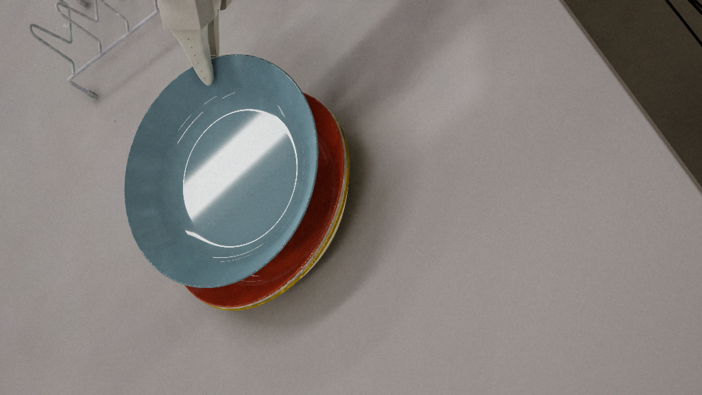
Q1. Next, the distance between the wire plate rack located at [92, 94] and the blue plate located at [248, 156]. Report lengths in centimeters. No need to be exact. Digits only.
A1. 35

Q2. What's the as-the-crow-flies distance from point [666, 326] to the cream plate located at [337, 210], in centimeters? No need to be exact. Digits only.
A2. 29

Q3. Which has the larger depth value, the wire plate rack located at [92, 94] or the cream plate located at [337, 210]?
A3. wire plate rack

